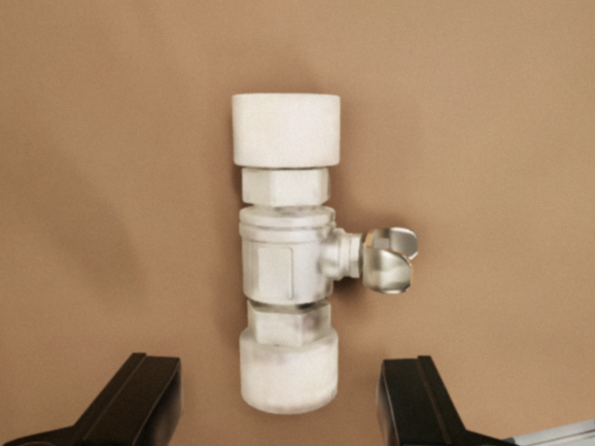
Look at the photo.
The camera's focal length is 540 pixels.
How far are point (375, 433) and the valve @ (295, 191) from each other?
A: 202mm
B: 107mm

B: 107mm

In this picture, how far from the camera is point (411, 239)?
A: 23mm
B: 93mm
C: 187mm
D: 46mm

C: 187mm

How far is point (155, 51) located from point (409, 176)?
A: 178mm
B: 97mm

B: 97mm

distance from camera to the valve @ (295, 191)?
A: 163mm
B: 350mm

A: 163mm

